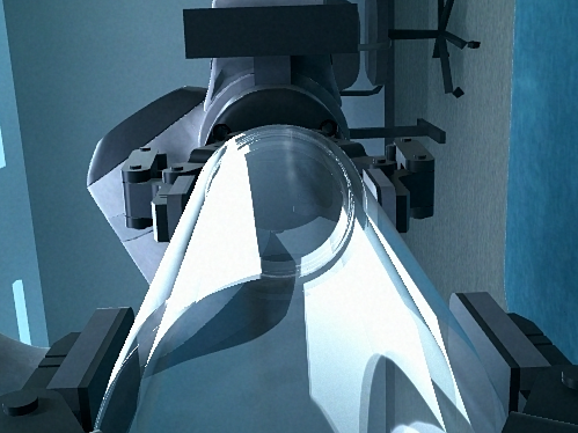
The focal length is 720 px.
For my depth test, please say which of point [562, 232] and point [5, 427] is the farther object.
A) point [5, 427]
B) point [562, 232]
B
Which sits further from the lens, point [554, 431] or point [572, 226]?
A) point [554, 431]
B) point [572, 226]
B
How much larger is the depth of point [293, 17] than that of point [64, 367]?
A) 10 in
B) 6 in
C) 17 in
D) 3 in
A
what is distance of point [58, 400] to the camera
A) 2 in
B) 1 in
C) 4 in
C
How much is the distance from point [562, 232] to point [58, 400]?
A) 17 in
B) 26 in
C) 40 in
B
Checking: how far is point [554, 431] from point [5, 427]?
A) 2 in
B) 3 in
B
